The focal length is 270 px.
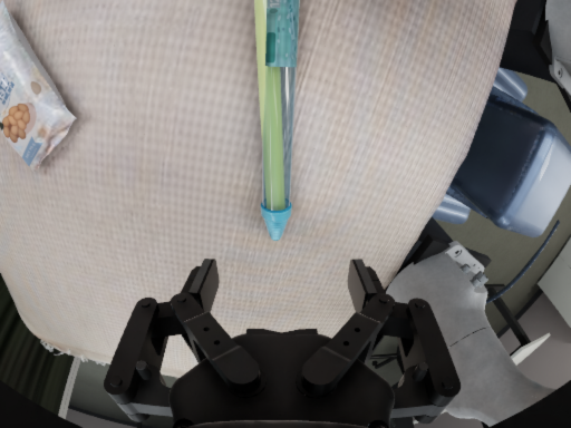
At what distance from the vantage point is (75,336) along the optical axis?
41.0cm

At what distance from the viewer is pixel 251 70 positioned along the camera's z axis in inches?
8.39

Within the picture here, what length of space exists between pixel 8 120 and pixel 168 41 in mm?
189

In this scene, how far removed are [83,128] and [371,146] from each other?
0.306 m

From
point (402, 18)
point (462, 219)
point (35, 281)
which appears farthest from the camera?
point (462, 219)

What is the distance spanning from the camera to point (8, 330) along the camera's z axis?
46.4cm

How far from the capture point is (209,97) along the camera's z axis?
22.1cm

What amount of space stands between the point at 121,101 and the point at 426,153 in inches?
13.07

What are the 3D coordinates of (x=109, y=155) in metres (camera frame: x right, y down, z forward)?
(-0.183, -0.061, 0.234)

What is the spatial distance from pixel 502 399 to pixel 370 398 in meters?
0.270

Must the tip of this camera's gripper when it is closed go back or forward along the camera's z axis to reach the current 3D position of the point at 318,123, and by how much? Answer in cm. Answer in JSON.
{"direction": "forward", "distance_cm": 7.4}

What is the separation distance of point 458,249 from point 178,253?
0.408 metres

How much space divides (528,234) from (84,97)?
2.339ft

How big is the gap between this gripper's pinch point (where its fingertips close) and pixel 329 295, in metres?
0.250

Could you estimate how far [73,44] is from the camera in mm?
163

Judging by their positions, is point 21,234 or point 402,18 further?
point 21,234

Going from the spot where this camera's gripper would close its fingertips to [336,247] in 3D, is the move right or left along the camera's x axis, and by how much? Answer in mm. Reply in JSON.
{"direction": "right", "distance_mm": 67}

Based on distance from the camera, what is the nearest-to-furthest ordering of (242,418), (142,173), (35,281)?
(242,418), (142,173), (35,281)

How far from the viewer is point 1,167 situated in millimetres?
206

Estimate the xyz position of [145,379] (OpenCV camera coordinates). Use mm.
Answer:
(-57, 67, 84)

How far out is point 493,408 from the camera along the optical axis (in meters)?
0.174

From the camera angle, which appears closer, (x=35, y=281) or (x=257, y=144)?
(x=257, y=144)

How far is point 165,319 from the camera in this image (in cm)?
11.7

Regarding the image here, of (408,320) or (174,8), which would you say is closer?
(408,320)

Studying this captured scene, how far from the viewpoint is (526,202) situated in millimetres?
311

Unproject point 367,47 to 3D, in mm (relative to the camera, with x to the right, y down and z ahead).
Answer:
(77, -156, 209)

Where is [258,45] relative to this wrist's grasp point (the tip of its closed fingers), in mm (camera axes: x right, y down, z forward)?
(-20, -169, 10)
